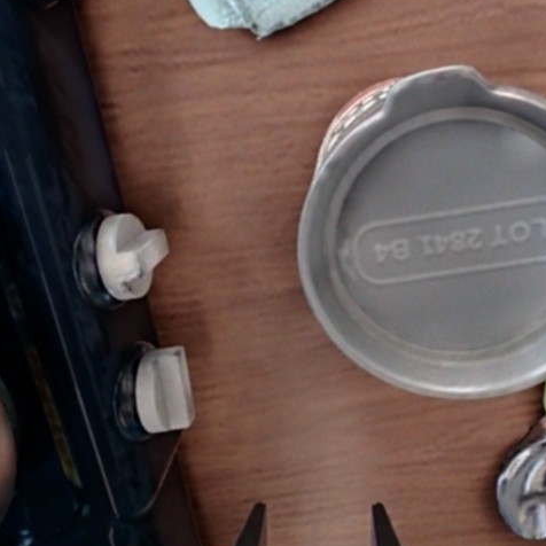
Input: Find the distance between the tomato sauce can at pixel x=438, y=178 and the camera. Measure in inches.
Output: Its depth is about 4.0 in.
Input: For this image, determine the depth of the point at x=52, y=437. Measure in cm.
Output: 17.1 cm.
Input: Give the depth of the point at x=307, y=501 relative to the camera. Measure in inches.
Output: Around 9.1 in.
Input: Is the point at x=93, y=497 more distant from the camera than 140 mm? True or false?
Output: true
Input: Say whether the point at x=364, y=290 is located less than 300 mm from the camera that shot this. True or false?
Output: true
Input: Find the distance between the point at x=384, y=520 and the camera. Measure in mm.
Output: Depth: 126 mm.
